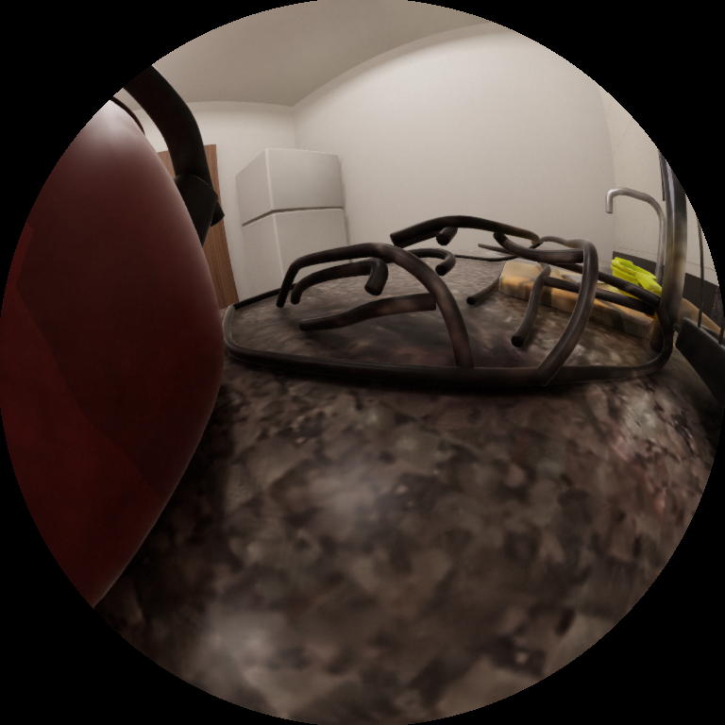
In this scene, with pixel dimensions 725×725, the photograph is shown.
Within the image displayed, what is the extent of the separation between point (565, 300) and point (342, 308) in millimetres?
152

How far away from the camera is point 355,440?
0.061 metres

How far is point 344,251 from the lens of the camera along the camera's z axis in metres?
0.100

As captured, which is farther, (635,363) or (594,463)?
(635,363)

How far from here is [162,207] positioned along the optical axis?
0.115 ft

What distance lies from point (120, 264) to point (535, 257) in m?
0.141

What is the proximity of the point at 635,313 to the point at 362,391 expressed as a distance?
0.618 feet

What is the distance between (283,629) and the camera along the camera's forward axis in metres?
0.022

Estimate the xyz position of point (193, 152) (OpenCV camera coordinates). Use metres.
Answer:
(-0.096, -0.120, 0.084)

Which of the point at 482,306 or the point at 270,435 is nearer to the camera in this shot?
the point at 270,435

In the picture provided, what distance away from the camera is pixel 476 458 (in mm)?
52

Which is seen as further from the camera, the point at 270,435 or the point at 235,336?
the point at 235,336

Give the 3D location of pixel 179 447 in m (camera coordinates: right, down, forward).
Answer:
(-0.036, 0.017, 0.038)

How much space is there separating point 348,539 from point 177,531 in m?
0.039

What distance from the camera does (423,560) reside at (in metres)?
0.033

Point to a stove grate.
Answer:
(530, 378)

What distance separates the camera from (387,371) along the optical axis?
78mm

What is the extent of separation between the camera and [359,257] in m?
0.097
